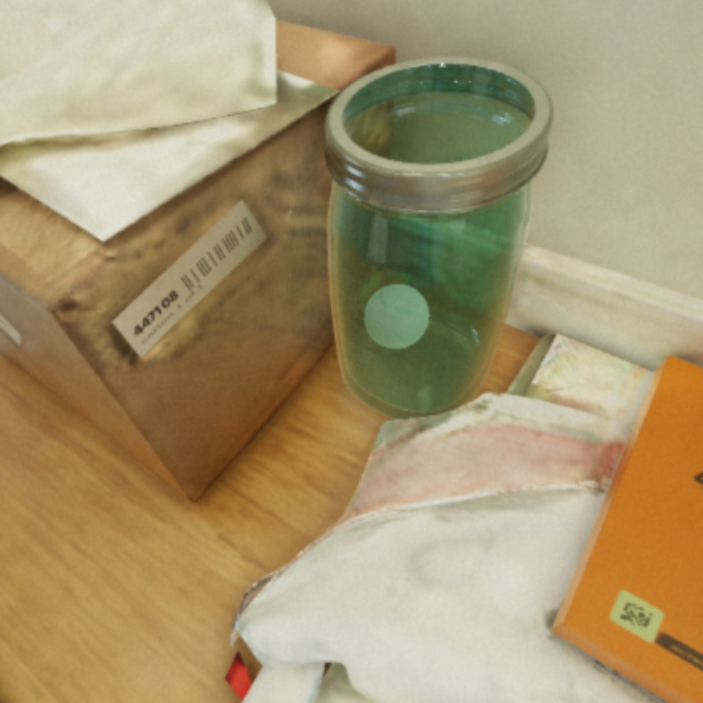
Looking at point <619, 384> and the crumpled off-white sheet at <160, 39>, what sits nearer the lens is the crumpled off-white sheet at <160, 39>.
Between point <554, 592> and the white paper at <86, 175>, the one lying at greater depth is point <554, 592>.
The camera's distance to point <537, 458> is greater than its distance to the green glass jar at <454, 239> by 51 mm.
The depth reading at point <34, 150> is 211 mm.
